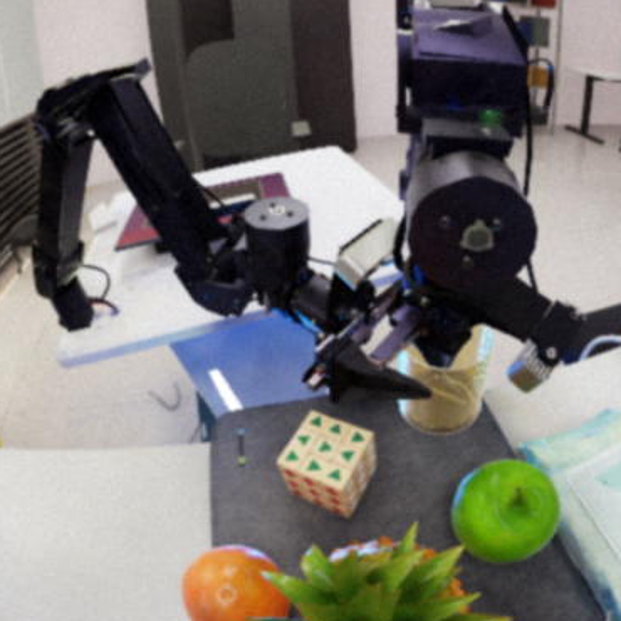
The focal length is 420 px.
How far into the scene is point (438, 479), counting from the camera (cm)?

About 33 cm.

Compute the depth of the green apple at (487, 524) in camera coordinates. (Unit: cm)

About 23 cm.

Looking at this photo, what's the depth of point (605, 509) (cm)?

About 24 cm.

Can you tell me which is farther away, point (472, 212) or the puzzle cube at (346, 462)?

The puzzle cube at (346, 462).

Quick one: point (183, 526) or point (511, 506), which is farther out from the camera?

Point (183, 526).

